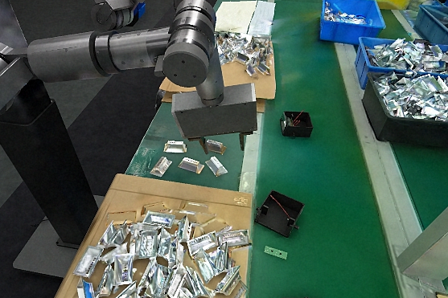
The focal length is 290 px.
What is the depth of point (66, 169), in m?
1.103
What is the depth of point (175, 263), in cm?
55.7
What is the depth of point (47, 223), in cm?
149.9
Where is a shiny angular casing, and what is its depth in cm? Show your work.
Pixel: (203, 261)
Edge pixels: (198, 250), (212, 277)
Apparent size = √((212 − 198)² + (277 − 250)²) = 30 px
Physical size ≈ 6.2 cm
Distance = focal length × physical size ÷ apparent size = 290 × 6.2 ÷ 30 = 59.9 cm
